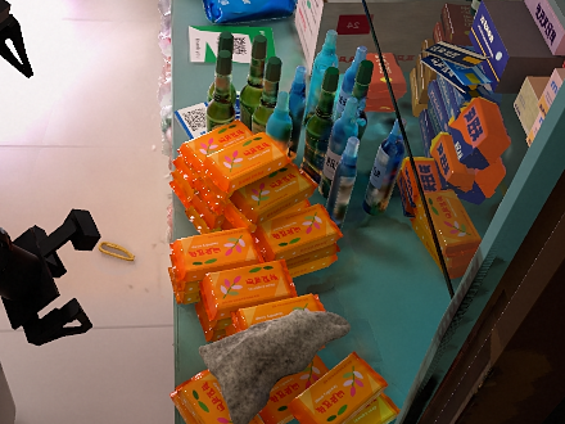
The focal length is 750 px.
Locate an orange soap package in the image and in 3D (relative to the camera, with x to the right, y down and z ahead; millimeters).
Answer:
[220, 293], at (-87, 113, 1045)

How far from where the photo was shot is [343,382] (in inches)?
39.88

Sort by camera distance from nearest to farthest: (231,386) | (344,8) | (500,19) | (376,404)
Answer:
1. (231,386)
2. (376,404)
3. (500,19)
4. (344,8)

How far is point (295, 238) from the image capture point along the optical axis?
1123mm

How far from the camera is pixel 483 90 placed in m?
1.091

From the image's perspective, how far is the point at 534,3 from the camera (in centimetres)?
110.5

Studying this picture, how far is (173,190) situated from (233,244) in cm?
20.0

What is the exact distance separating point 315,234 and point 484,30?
0.395m

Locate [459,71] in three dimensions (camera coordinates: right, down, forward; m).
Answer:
(0.257, -0.205, 1.095)

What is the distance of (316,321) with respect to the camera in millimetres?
1007

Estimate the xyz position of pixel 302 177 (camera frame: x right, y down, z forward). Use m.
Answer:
(0.031, -0.053, 1.163)

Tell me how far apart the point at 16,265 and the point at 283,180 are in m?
0.463

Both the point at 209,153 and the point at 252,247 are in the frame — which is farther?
the point at 209,153

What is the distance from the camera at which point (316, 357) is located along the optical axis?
3.493ft

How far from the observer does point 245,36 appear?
1.556m

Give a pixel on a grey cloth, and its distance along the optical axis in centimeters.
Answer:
(289, 353), 98.5 centimeters

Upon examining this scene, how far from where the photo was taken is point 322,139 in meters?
1.216

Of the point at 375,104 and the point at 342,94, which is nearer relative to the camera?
the point at 342,94

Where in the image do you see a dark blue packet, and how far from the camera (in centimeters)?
[453, 68], 109.9 centimeters

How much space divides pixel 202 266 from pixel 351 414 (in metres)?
0.288
